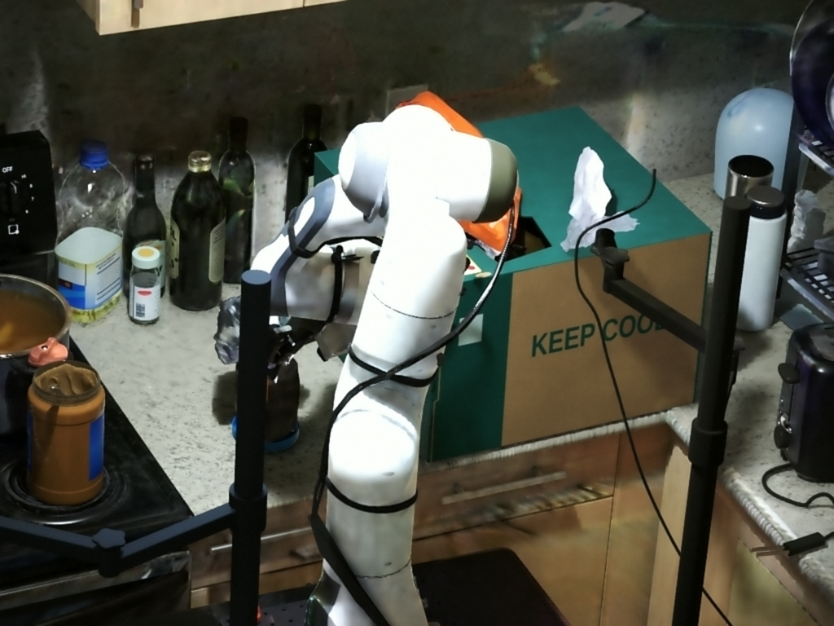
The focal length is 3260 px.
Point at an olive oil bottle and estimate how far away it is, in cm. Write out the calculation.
Position in the image: (205, 259)
Opposite edges: (170, 240), (224, 242)
Span in pixels = √((224 - 170)² + (242 - 240)²) = 54 px
Physical span ≈ 8.2 cm
Distance = focal length × physical span / span in pixels = 3260 × 8.2 / 54 = 495.0 cm
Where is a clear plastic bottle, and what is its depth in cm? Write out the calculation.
Position in the image: (97, 209)
Opposite edges: (87, 322), (91, 140)
Span in pixels = √((91 - 87)² + (322 - 140)²) = 182 px
Physical span ≈ 28.1 cm
Distance = focal length × physical span / span in pixels = 3260 × 28.1 / 182 = 503.3 cm
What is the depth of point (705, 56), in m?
5.299
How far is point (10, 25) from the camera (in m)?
4.707
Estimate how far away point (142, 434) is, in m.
4.658
